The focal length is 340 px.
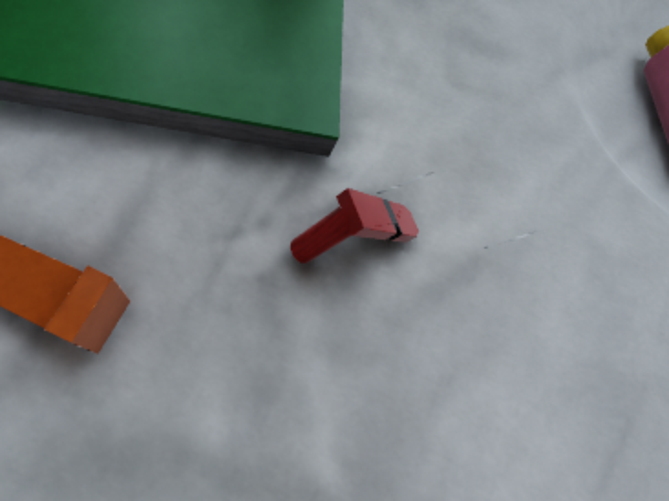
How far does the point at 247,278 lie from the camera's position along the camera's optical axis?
0.15m

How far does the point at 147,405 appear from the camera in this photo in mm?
112

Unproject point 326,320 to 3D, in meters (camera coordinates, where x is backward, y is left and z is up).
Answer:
(-0.156, 0.007, -0.034)

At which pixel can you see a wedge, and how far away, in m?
(79, 304), 0.095 m

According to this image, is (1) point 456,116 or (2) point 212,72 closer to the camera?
(2) point 212,72

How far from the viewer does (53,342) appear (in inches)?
4.28

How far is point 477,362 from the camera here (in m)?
0.17

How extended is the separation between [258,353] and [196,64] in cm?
14.3

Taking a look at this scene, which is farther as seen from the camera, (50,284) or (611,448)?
(611,448)

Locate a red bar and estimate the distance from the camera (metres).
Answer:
(351, 209), 0.144 metres

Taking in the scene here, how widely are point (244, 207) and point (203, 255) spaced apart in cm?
3.3

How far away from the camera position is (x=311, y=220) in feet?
0.58

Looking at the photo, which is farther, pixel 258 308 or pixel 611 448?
pixel 611 448

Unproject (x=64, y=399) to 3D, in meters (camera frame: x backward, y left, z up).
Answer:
(-0.101, 0.105, -0.057)

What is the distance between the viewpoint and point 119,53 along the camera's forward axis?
16.1cm

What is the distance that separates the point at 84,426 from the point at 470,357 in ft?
0.56

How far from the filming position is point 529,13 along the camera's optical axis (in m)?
0.29

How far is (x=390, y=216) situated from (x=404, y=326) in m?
0.05

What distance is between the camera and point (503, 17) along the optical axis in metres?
0.28
